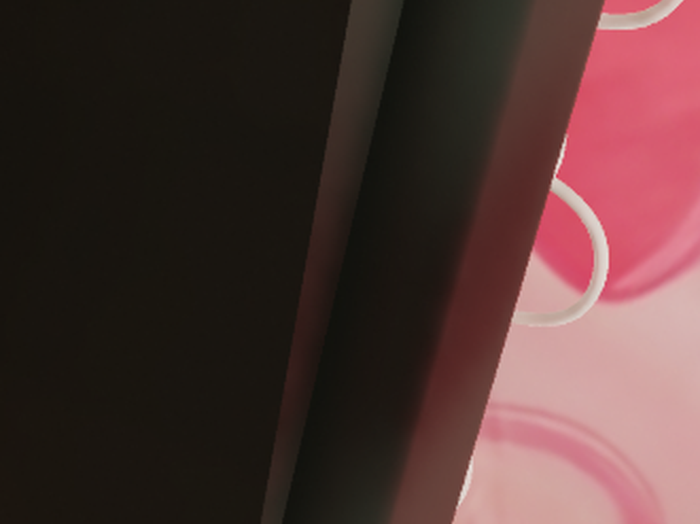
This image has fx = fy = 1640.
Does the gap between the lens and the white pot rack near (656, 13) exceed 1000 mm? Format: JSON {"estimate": false}
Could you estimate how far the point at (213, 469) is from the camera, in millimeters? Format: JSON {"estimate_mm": 62}
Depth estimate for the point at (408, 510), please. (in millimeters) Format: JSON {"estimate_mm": 69}
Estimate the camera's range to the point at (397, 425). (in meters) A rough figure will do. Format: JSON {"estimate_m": 0.06}
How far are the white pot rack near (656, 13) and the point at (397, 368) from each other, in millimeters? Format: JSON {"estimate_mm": 397}
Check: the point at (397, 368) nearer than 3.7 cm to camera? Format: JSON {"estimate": false}
